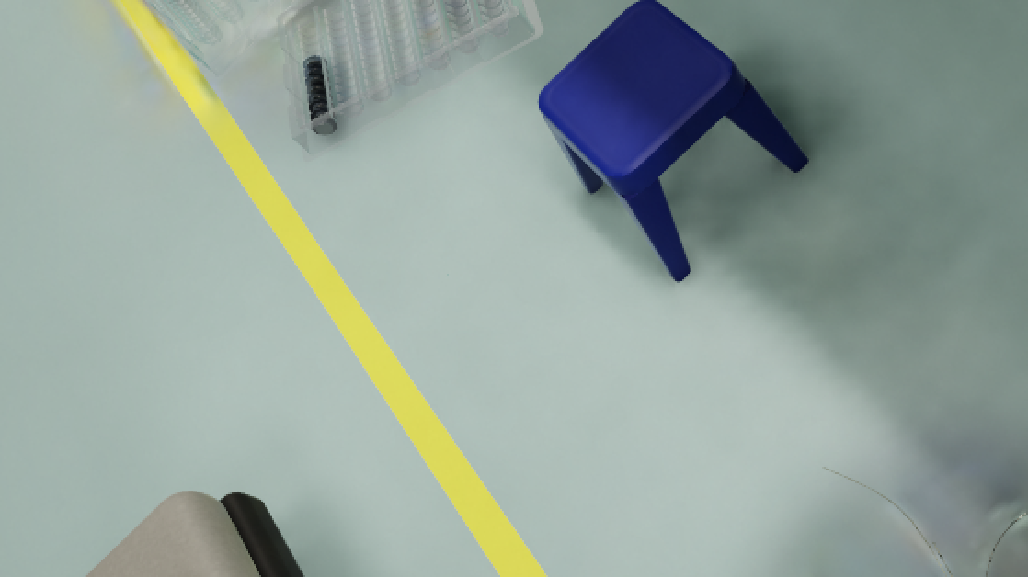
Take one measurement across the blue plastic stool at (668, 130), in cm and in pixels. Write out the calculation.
Actual span: about 19.1 cm
Edges: (608, 186), (737, 67)
Span in pixels = sqrt((737 - 608)^2 + (186 - 67)^2) = 176 px
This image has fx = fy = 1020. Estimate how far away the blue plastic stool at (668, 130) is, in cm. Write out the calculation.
Depth = focal length * actual span / span in pixels = 1020 * 19.1 / 176 = 110.7 cm
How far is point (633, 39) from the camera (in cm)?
118.4
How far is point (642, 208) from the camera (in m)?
1.15
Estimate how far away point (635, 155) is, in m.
1.11
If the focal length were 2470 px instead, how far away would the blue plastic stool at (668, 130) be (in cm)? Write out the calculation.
Depth = focal length * actual span / span in pixels = 2470 * 19.1 / 176 = 268.1 cm
